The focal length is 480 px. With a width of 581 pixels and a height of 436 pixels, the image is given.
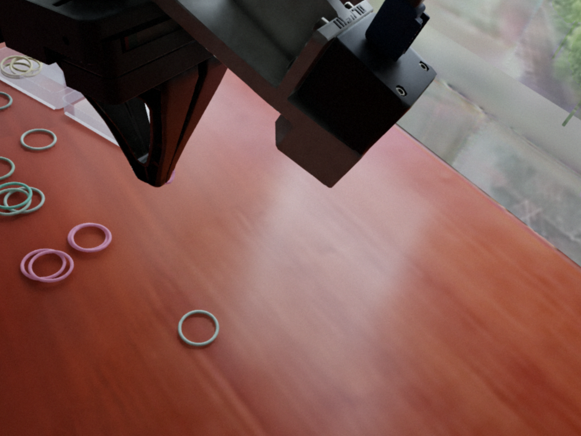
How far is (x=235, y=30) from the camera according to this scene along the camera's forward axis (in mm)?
152

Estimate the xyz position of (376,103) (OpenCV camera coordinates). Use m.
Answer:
(0.025, -0.034, 0.140)

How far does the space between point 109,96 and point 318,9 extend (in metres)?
0.069

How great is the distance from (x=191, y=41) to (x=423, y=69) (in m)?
0.081

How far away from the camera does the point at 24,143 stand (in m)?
0.306

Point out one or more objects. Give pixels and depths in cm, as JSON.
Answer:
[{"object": "pink rubber band", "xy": [109, 240], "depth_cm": 26.8}]

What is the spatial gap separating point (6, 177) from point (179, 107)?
0.511 ft

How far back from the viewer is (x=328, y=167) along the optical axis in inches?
6.40

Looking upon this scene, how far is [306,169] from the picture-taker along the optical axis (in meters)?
0.167

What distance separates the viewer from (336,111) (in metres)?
0.149

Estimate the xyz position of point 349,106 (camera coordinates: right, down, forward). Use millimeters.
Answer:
(18, -34, 145)

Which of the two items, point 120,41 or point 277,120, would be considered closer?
point 120,41

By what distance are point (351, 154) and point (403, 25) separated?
41mm

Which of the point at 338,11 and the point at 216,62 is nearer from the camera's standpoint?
the point at 338,11

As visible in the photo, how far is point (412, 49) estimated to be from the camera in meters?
0.154

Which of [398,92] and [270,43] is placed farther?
[270,43]

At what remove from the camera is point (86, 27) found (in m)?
0.133

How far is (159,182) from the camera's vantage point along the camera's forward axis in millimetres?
233
